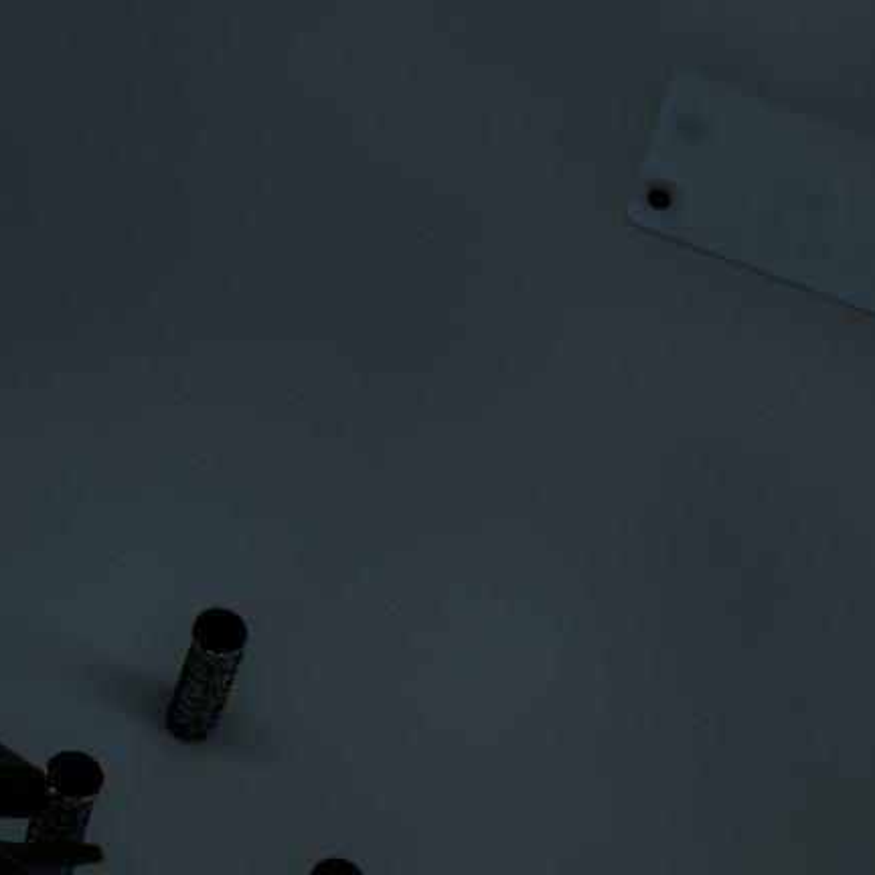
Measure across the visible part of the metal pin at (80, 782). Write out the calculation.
True size ≈ 1.6 cm
Edge pixels: (44, 782), (103, 782)
Size in the image = 103 - 44 = 59 px
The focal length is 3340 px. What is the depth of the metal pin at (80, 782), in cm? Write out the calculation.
Distance from the camera = focal length × true size / size in the image = 3340 × 1.6 / 59 = 90.6 cm
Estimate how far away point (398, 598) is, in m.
1.053
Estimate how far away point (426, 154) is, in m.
1.142
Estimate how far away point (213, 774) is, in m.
1.013
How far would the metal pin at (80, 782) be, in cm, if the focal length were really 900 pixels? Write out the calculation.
Distance from the camera = focal length × true size / size in the image = 900 × 1.6 / 59 = 24.4 cm
